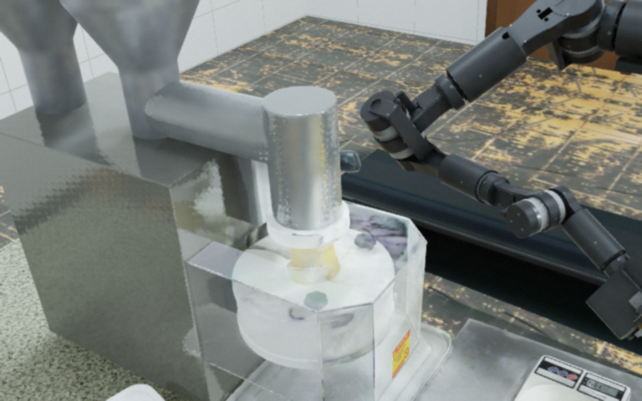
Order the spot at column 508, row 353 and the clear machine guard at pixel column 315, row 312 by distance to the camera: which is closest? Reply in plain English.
The clear machine guard at pixel column 315, row 312 is the nearer one.
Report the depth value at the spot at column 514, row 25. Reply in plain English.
Roughly 130.4 centimetres from the viewpoint.
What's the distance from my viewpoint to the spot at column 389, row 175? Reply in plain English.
294.8 centimetres, roughly.
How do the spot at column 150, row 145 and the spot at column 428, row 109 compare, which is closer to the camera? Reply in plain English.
The spot at column 150, row 145 is nearer the lens.
